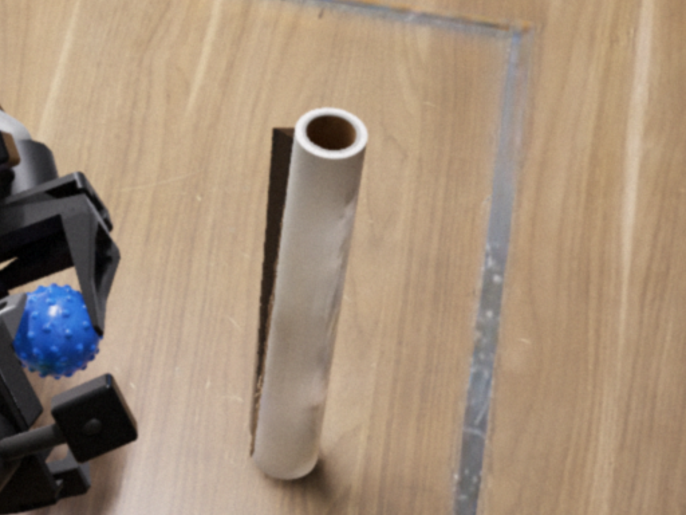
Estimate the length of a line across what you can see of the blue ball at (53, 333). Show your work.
Real size ~ 6.0 cm
Opposite edges: (33, 292), (73, 374)
Apparent size = sqrt((73 - 33)**2 + (374 - 292)**2) = 91 px
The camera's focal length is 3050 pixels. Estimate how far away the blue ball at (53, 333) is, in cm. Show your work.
Depth = focal length * real size / apparent size = 3050 * 6.0 / 91 = 201.1 cm
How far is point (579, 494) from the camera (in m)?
2.123
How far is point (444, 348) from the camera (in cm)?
220.5
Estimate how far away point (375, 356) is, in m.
2.193
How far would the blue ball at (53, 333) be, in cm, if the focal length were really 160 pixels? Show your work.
Depth = focal length * real size / apparent size = 160 * 6.0 / 91 = 10.5 cm
